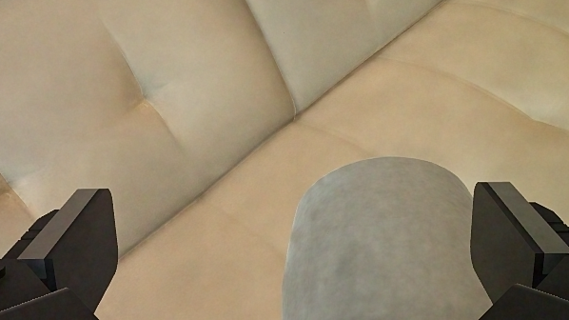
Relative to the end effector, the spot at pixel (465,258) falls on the right.
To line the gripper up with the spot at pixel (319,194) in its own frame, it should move 0.014 m to the right and 0.054 m down.
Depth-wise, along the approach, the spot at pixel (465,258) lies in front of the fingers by 0.090 m.
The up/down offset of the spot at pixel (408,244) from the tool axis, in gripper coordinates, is 0.055 m down.
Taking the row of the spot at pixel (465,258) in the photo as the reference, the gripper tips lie above it.
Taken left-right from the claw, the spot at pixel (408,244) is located 0.049 m to the right.
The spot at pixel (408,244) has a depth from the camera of 0.256 m.
